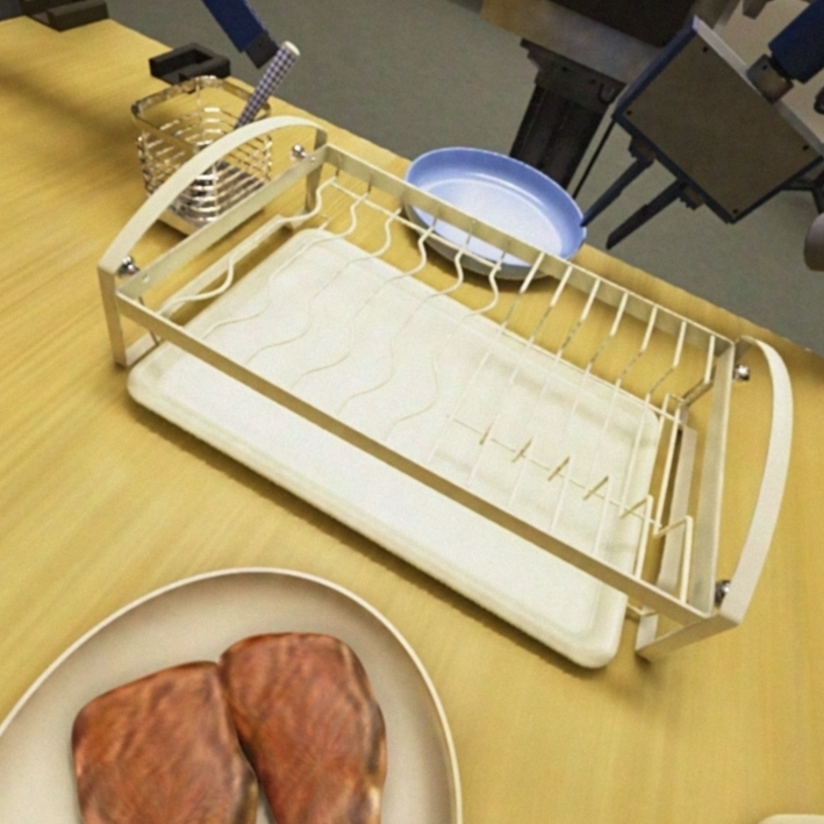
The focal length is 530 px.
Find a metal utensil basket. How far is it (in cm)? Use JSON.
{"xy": [160, 134], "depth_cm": 41.0}
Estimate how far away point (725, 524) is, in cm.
43.4
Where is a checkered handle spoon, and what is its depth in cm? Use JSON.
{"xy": [281, 57], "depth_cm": 44.3}
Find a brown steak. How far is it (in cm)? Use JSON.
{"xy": [288, 690], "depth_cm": 27.2}
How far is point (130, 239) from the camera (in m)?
0.321
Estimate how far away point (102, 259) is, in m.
0.320
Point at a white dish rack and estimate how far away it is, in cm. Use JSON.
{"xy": [659, 595], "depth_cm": 29.0}
